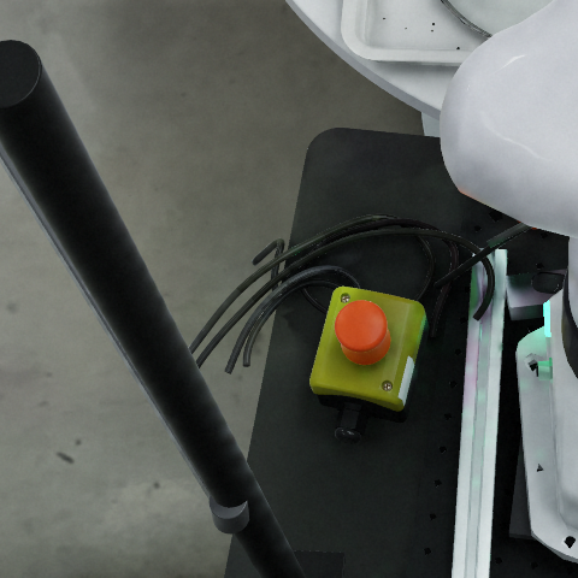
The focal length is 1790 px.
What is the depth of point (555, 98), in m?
0.940
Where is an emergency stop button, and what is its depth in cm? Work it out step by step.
Position in the image: (367, 324)
Endpoints: (350, 303), (376, 361)
Size in the image = √((376 - 350)² + (361 - 303)²) = 64 px
Real size ≈ 4.8 cm
Distance = focal length · real size / size in the image = 1790 · 4.8 / 64 = 134.2 cm
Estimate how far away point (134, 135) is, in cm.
244.6
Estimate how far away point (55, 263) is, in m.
2.381
